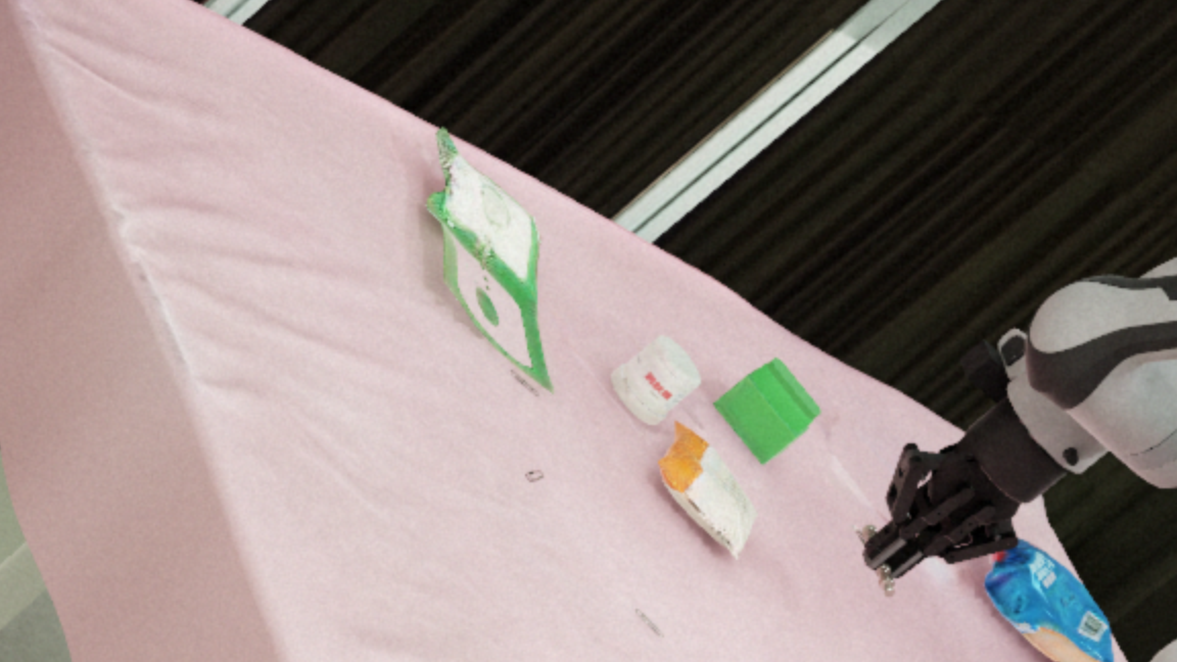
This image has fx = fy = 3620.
the green toy block near (777, 401) width (real): 0.07 m
sensor-to-green toy block near (777, 401) distance: 2.97 m
